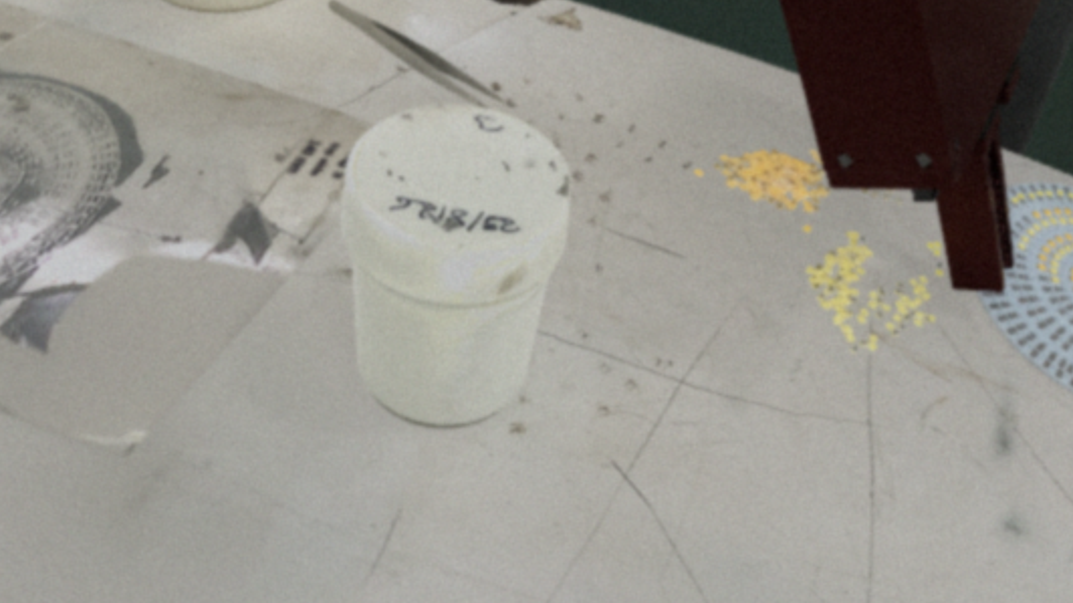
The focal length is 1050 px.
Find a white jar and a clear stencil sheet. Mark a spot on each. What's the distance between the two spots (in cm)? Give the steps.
White jar: at (452, 382), depth: about 32.6 cm
Clear stencil sheet: at (148, 204), depth: about 41.3 cm
Difference in the image plane: about 13.6 cm
Depth difference = 41.3 - 32.6 = 8.7 cm
Total distance = sqrt(difference in the image plane^2 + depth difference^2) = sqrt(13.6^2 + 8.7^2) = 16.1 cm
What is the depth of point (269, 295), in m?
0.38
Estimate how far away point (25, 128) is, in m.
0.44
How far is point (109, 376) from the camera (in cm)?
35.1
